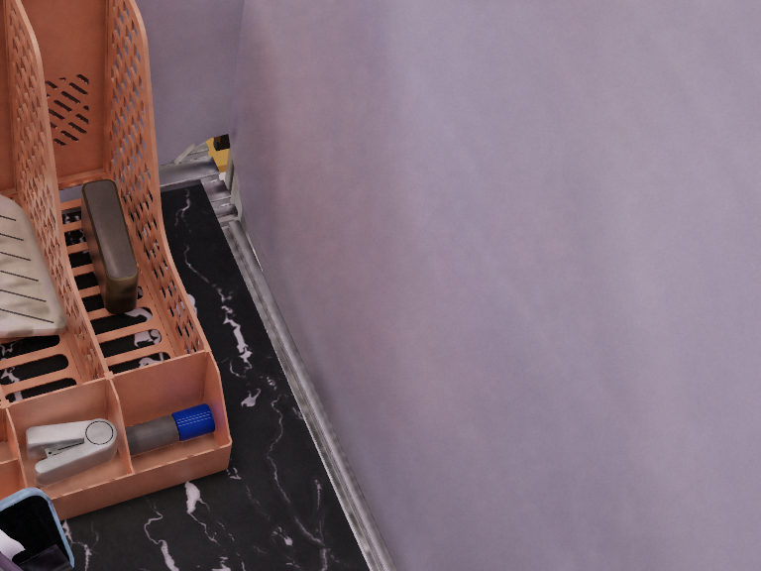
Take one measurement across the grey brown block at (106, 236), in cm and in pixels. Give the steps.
Actual size: about 11.8 cm
Opposite edges: (92, 181), (127, 312)
Apparent size = sqrt((127 - 92)^2 + (312 - 181)^2) = 136 px
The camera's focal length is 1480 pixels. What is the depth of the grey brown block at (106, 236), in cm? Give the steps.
Depth = focal length * actual size / apparent size = 1480 * 11.8 / 136 = 128.4 cm
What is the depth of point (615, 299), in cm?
73.5
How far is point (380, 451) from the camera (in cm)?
116.8
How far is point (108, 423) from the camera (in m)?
1.149
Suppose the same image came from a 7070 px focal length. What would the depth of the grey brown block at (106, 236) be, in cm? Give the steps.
Depth = focal length * actual size / apparent size = 7070 * 11.8 / 136 = 613.4 cm
